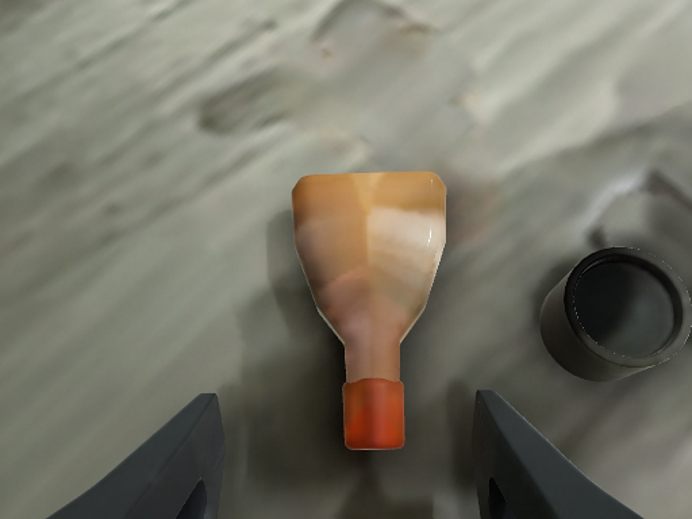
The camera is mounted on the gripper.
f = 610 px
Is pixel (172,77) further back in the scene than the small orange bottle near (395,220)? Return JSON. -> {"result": true}
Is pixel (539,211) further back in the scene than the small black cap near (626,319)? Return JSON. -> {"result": true}
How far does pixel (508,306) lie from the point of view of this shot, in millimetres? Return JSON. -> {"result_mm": 137}
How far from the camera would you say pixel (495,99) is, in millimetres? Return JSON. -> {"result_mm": 156}
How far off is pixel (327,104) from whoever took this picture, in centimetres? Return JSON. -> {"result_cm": 15.7}
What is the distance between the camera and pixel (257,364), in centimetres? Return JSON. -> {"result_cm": 13.5}
